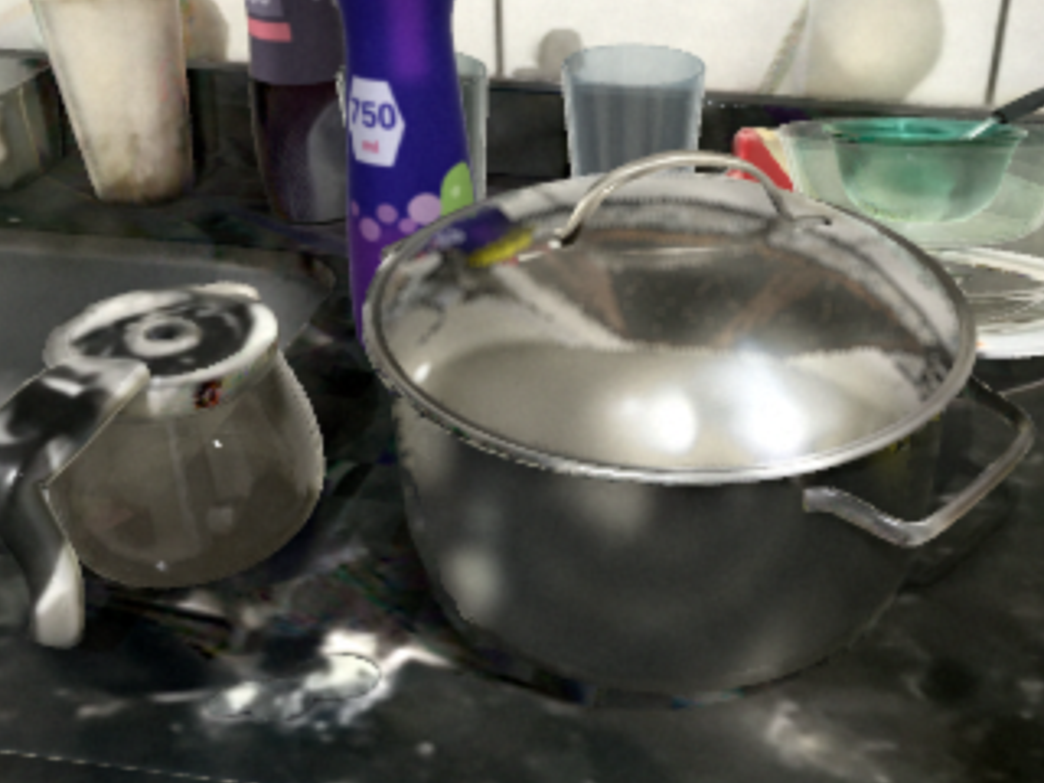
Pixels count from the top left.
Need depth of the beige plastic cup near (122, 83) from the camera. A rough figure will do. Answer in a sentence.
I'd say 74 cm.
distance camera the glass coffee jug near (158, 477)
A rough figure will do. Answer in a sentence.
The glass coffee jug near (158, 477) sits about 42 cm away.
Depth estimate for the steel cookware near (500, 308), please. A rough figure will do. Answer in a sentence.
The camera is 38 cm from the steel cookware near (500, 308).
